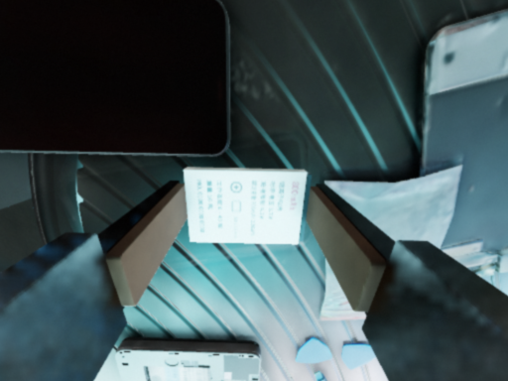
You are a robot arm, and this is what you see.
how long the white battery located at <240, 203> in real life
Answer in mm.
51
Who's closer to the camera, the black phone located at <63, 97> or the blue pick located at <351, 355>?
black phone
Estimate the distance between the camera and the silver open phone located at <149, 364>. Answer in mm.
156
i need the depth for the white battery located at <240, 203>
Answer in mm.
83
